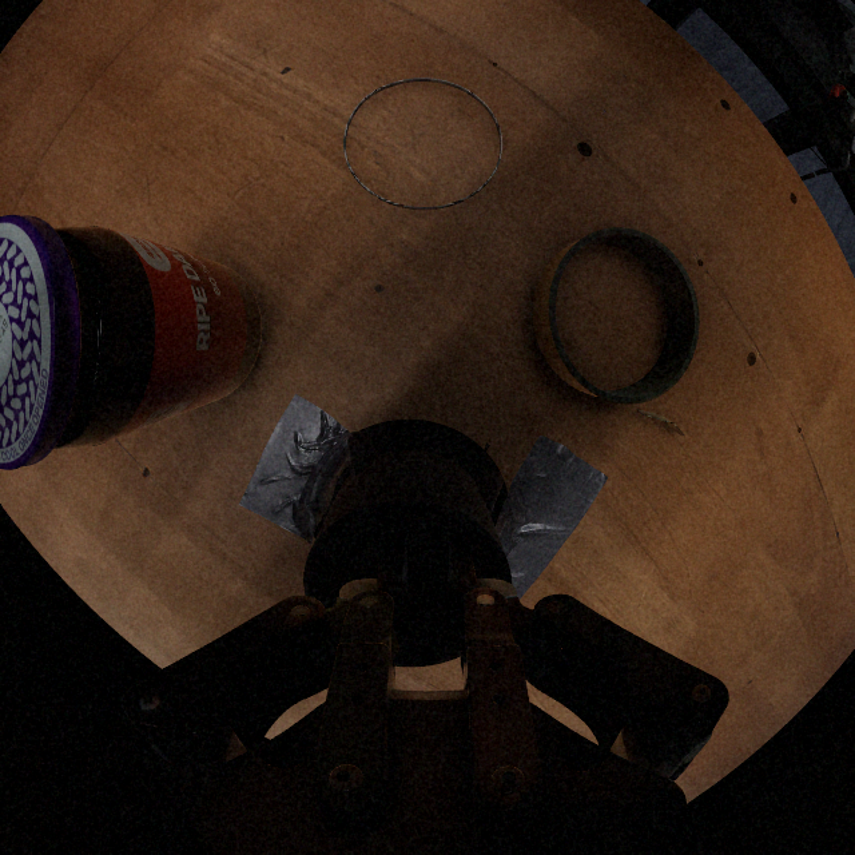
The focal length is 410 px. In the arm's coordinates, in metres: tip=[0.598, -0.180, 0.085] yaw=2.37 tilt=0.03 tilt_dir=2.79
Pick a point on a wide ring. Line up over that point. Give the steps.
Wide ring: at (675, 299)
Going straight down, the gripper lands at: (424, 501)
Gap right in the image ~ 0.129 m
Gap up in the image ~ 0.106 m
Image right, in the arm's axes = (cos(yaw), sin(yaw)) = (cos(2.37), sin(2.37)) = (-0.717, 0.697)
Image up, in the arm's axes = (-sin(yaw), cos(yaw)) = (-0.697, -0.717)
Move = gap right * image right + gap up * image up = 0.129 * (-0.717, 0.697) + 0.106 * (-0.697, -0.717) = (-0.166, 0.014) m
Target = tip + move = (0.598, -0.180) + (-0.166, 0.014) = (0.432, -0.166) m
Length of the move = sqrt((-0.166)**2 + 0.014**2) = 0.167 m
Lined up before moving (within 0.02 m)? 0.167 >= 0.02, so no
